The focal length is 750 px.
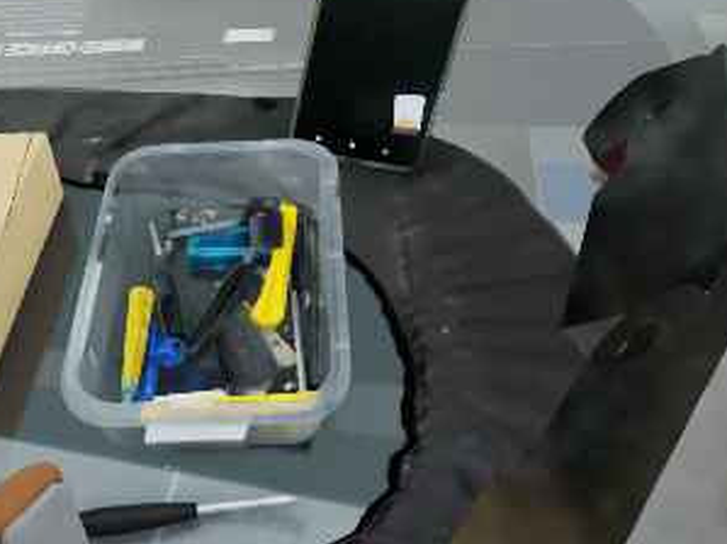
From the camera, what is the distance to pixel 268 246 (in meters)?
0.389

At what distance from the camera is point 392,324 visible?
0.378 metres

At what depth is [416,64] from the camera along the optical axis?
430 mm

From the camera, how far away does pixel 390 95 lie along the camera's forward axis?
17.18 inches

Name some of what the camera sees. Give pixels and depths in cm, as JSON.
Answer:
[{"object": "clear plastic tool tray", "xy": [183, 176], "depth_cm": 40.5}, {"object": "black phone", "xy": [373, 40], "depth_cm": 42.9}]

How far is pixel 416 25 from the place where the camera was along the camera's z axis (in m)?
0.425

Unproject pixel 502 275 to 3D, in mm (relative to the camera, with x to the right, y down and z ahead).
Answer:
(65, 3, 399)

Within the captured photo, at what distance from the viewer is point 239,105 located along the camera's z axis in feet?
1.594

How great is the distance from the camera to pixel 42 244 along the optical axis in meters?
0.392

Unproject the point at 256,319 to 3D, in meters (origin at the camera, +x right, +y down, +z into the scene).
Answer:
(-0.054, 0.023, 0.360)

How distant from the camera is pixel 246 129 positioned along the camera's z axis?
0.469 meters
